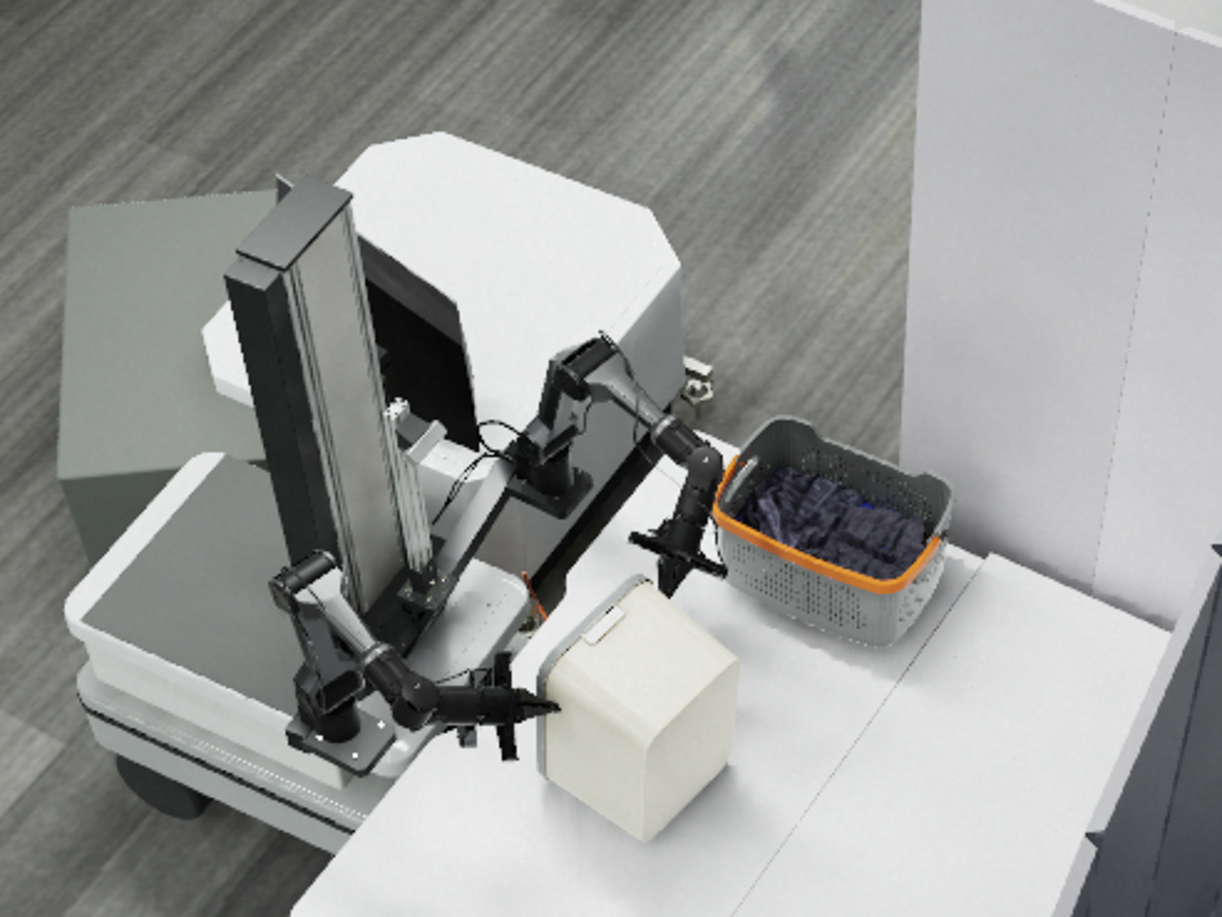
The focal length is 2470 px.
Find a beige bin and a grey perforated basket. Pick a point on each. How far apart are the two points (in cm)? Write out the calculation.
Beige bin: pixel (639, 734), depth ≈ 365.3 cm
Grey perforated basket: pixel (870, 602), depth ≈ 402.7 cm
Offset in the image plane ≈ 41.3 cm
Depth offset = 402.7 − 365.3 = 37.4 cm
Distance = √(offset in the image plane² + depth offset²) = √(41.3² + 37.4²) = 55.7 cm
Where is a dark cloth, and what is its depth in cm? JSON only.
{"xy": [798, 498], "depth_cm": 423.5}
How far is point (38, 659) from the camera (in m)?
5.07
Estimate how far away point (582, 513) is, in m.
5.16
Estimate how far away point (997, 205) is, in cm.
368.6
